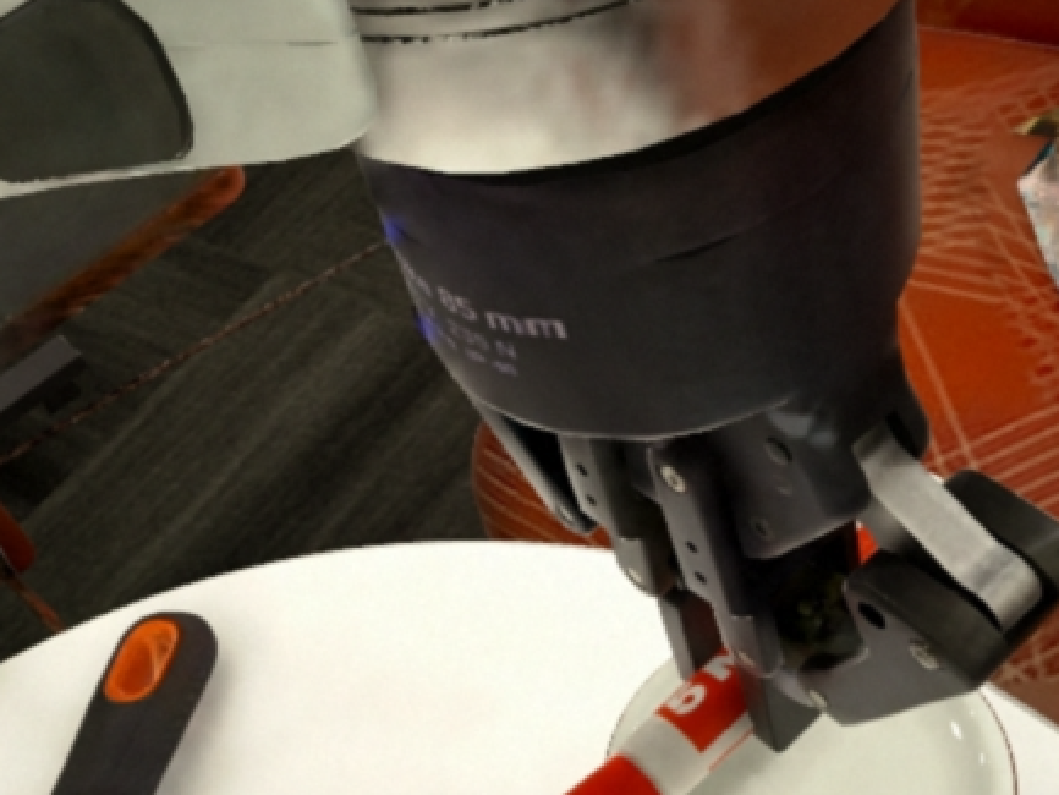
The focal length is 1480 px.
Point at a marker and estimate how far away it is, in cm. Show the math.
Pixel: (698, 735)
Edges: (668, 697), (723, 758)
Span in the image = √((723 − 668)² + (758 − 697)²) = 82 px
Actual span ≈ 1.7 cm
Depth = focal length × actual span / span in the image = 1480 × 1.7 / 82 = 30.7 cm
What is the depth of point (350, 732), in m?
0.50
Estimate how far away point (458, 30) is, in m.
0.15
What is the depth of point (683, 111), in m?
0.15
